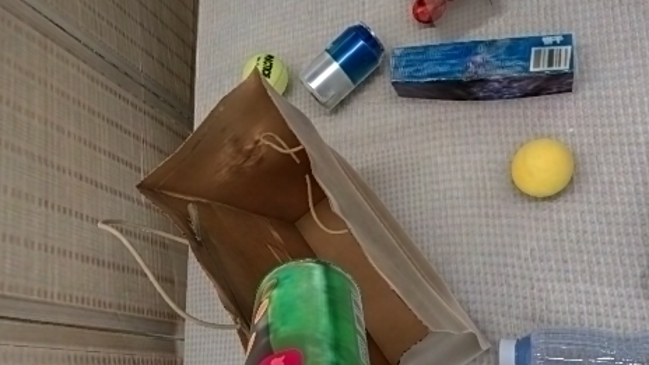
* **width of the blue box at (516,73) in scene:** 7.0 centimeters
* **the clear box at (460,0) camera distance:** 63.1 centimeters
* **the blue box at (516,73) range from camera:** 60.1 centimeters
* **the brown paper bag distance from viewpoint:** 62.5 centimeters
